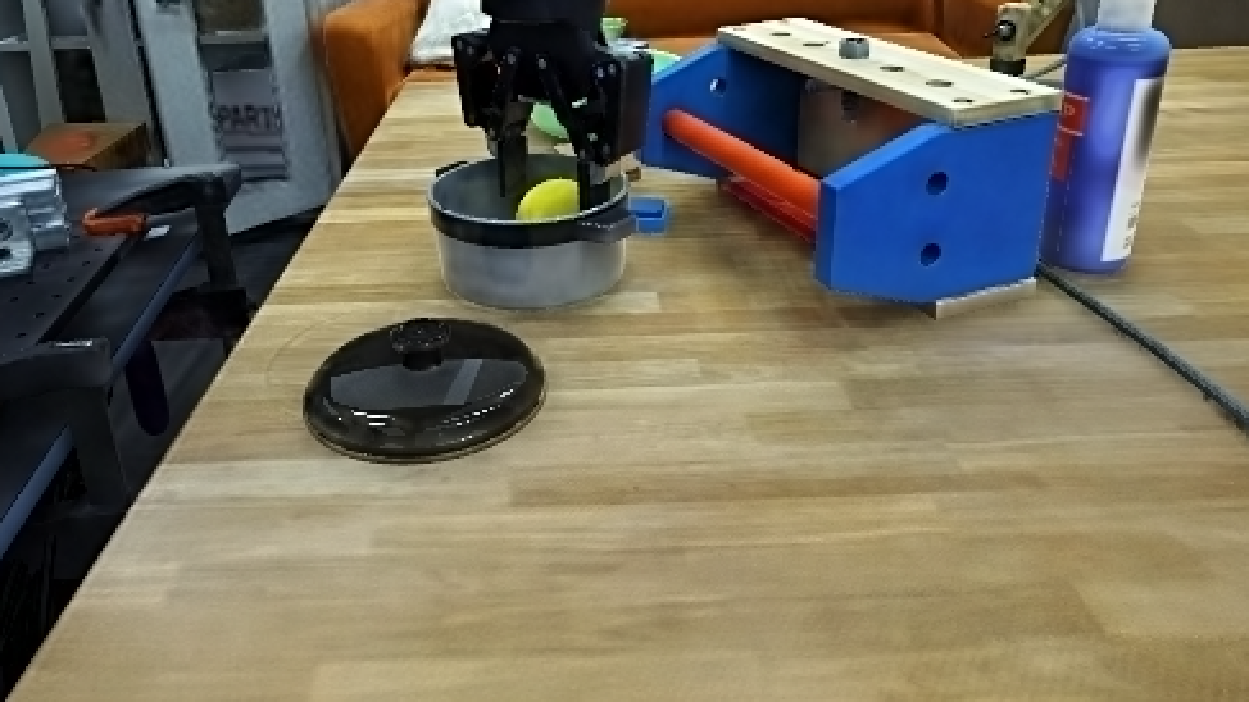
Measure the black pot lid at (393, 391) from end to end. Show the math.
Physical span ~ 12.1 cm
Opposite edges: (305, 391), (548, 391)
Span in the image = 548 - 305 = 243 px
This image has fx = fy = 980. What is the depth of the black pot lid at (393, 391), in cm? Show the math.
Depth = focal length * physical span / span in the image = 980 * 12.1 / 243 = 48.8 cm
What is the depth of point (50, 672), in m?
0.343
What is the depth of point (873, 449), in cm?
43.7
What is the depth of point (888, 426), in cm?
45.3
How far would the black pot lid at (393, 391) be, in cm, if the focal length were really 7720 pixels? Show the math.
Depth = focal length * physical span / span in the image = 7720 * 12.1 / 243 = 384.4 cm
